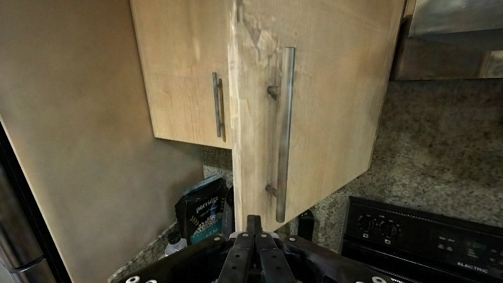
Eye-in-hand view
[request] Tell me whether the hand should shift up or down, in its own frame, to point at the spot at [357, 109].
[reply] It's up in the gripper's frame.
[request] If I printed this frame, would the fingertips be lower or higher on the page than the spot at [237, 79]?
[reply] In the frame, the fingertips appear lower than the spot at [237, 79].
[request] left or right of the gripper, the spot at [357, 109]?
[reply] The spot at [357, 109]? right.
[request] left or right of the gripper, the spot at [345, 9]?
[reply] The spot at [345, 9]? right.
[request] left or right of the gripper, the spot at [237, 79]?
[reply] The spot at [237, 79]? left.
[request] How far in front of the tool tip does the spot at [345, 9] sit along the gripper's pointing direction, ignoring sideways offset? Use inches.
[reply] About 3.1 in.
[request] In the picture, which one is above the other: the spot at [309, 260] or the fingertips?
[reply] In the picture, the fingertips are above the spot at [309, 260].
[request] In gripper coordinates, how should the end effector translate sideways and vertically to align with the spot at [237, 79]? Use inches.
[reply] Shift 0.6 in left and 5.6 in up.
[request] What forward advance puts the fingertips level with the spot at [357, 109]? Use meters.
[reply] 0.184 m forward.
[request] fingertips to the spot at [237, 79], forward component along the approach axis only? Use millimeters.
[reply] The spot at [237, 79] is 8 mm ahead.
